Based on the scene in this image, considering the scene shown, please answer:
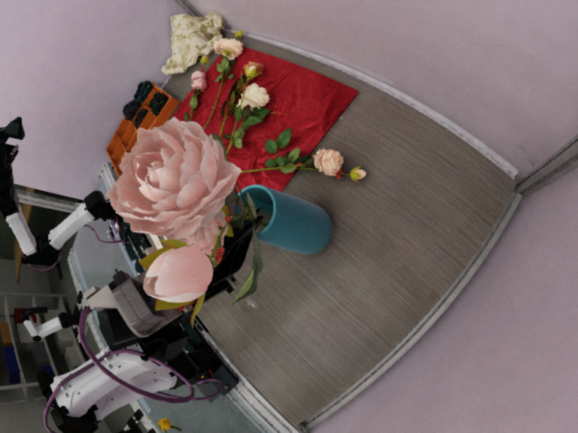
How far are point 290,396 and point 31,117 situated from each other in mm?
1210

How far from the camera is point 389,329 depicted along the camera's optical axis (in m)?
0.437

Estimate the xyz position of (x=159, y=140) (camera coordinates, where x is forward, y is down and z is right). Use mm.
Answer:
(131, -43, -74)

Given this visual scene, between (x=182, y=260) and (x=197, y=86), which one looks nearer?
(x=182, y=260)

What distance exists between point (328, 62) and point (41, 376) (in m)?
0.895

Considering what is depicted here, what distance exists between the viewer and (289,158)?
0.534 m

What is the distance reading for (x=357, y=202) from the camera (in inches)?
19.79

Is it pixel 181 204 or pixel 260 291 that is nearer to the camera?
pixel 181 204

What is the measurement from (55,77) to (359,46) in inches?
38.77

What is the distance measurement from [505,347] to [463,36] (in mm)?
390

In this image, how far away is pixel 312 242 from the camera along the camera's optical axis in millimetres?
446

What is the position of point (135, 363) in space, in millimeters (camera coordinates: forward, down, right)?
(283, 208, -217)

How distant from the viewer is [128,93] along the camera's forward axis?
0.838m

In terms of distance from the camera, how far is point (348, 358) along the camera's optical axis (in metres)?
0.456

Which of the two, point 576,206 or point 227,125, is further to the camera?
point 227,125

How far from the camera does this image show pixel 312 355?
1.593ft

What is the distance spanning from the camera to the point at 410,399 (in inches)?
10.60
